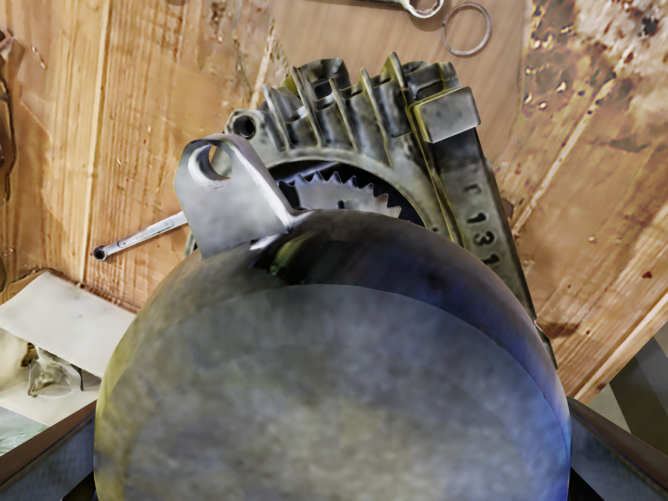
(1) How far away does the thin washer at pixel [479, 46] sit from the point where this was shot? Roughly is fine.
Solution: 23 cm
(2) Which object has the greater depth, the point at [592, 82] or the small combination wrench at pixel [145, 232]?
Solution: the small combination wrench at pixel [145, 232]
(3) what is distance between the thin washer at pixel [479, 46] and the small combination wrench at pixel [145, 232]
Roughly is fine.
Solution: 24 cm
